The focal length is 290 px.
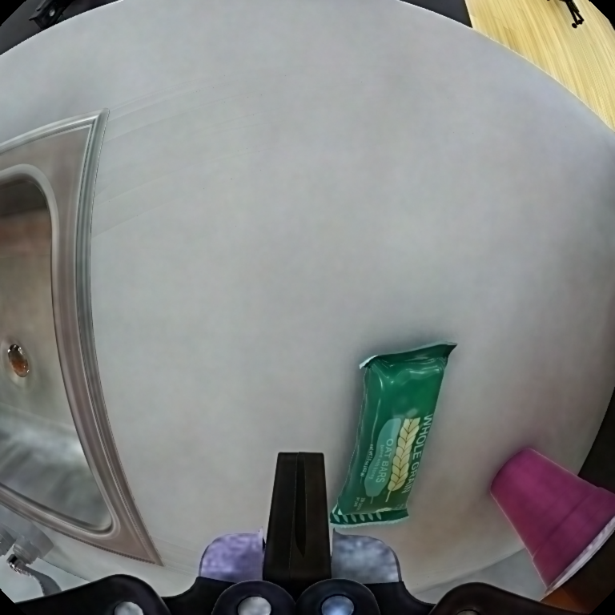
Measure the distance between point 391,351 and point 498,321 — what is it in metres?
0.08

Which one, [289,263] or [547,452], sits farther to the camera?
[547,452]

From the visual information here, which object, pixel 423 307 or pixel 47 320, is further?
pixel 47 320

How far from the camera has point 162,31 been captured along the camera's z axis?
0.333ft

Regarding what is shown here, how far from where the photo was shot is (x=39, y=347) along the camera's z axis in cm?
22.9

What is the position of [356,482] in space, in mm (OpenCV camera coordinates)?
(28, 99, 141)

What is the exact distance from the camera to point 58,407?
0.24 m

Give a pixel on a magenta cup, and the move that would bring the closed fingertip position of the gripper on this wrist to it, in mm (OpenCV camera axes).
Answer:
[564, 499], offset (185, 90, 41)

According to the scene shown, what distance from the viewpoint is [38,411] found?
0.785ft

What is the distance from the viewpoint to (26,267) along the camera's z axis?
8.30 inches

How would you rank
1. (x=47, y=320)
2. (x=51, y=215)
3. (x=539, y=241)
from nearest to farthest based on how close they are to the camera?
(x=51, y=215) < (x=539, y=241) < (x=47, y=320)

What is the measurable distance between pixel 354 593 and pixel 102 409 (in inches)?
6.80

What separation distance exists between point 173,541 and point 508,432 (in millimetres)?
288

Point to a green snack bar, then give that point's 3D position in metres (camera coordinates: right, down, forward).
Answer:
(394, 414), at (0.043, 0.053, 0.131)

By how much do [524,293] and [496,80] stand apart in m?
0.16

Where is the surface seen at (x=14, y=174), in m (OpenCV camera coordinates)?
(-0.194, -0.088, 0.103)

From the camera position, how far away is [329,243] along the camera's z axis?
13.7 centimetres

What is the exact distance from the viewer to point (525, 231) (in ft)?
0.49

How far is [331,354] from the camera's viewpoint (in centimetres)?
14.7
